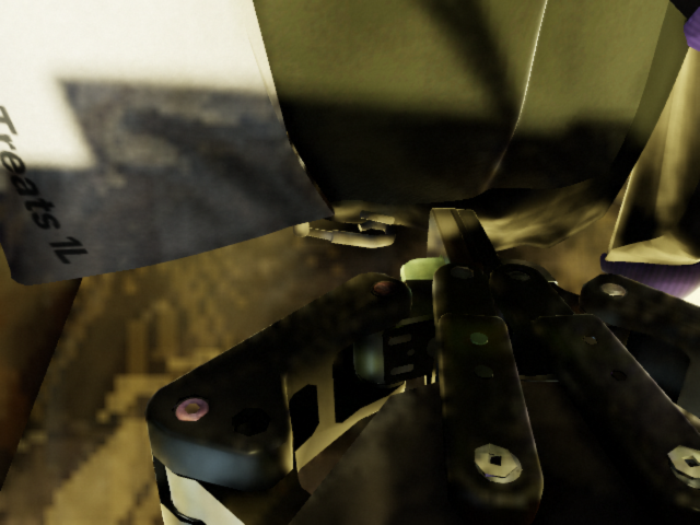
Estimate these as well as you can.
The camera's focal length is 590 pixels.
Could you check which is nearer to the camera, pixel column 223, row 125 or pixel column 54, row 280? That's pixel column 223, row 125.
please estimate depth for pixel column 405, row 432 Roughly 9.0 cm from the viewpoint.
Measure how far pixel column 223, row 125 and pixel column 193, row 144 are from each other. Around 0.7 cm, point to point.
Is pixel column 193, row 144 further back in the scene than pixel column 48, row 316? no
